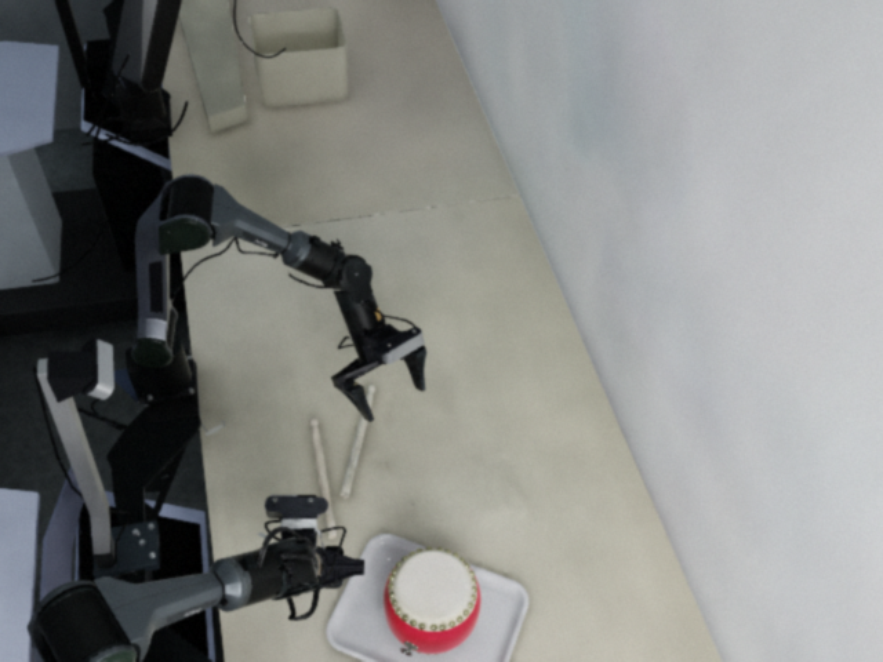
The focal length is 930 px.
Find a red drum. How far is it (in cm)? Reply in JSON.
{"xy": [443, 596], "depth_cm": 127.2}
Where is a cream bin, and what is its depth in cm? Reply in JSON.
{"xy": [305, 65], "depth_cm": 207.7}
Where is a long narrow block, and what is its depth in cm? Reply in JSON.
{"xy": [209, 68], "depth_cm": 216.0}
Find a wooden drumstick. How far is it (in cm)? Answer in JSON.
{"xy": [355, 455], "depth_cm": 152.7}
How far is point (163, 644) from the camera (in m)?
1.309
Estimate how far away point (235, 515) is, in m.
1.466
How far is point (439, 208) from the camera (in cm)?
194.3
